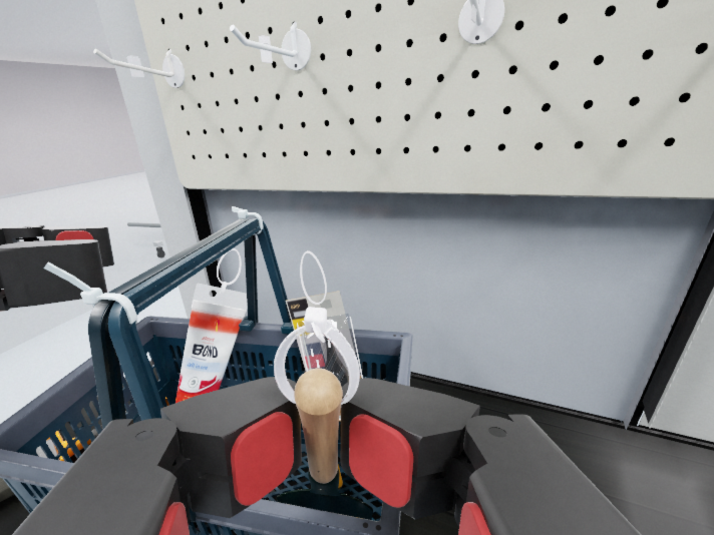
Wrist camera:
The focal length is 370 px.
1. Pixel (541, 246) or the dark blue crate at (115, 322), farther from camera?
pixel (541, 246)
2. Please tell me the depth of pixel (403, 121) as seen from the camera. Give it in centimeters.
38.1
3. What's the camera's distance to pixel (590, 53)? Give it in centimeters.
31.6
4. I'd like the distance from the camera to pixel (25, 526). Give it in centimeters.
7.8
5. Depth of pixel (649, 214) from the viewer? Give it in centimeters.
36.2
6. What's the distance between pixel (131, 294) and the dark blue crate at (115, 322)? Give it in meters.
0.016
